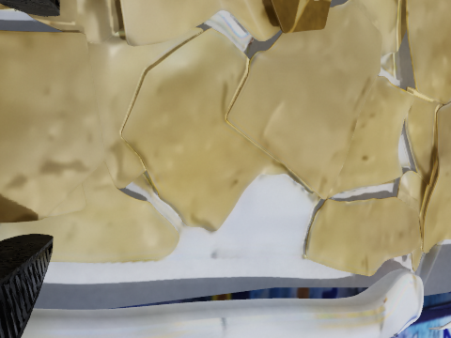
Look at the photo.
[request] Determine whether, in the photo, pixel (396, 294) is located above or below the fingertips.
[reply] Below.
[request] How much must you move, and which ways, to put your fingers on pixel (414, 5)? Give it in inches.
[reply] Right 6.1 inches, up 2.9 inches, forward 5.5 inches.
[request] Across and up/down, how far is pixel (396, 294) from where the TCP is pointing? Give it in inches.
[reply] Right 5.7 inches, down 3.8 inches.
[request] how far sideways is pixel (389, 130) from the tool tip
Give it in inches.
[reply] Right 5.6 inches.
